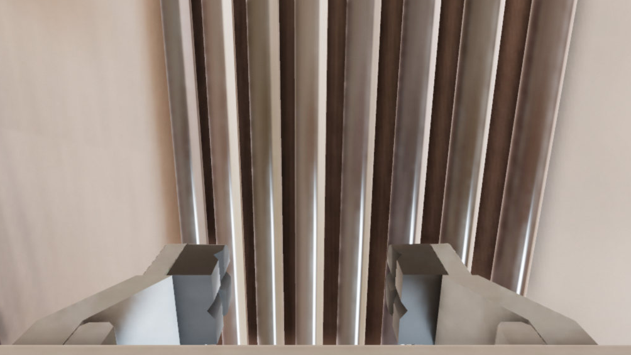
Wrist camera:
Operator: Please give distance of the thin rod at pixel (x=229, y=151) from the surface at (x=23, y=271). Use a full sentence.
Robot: The estimated distance from the surface at (x=23, y=271) to the thin rod at pixel (x=229, y=151) is 154 mm.
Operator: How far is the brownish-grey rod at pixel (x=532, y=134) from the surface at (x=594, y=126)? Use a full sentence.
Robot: Taking depth into account, the brownish-grey rod at pixel (x=532, y=134) and the surface at (x=594, y=126) are 19 mm apart.
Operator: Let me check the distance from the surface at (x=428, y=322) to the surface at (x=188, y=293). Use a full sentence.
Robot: From the surface at (x=428, y=322) to the surface at (x=188, y=293) it is 52 mm.
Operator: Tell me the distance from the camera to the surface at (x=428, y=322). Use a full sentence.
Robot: The surface at (x=428, y=322) has a depth from the camera of 89 mm.
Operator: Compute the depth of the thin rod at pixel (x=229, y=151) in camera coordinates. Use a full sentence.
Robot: The z-distance from the camera to the thin rod at pixel (x=229, y=151) is 136 mm.
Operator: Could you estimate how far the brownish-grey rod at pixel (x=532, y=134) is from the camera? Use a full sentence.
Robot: The photo places the brownish-grey rod at pixel (x=532, y=134) at a depth of 103 mm.
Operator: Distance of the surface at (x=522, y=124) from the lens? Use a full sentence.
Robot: The range from the camera to the surface at (x=522, y=124) is 104 mm.
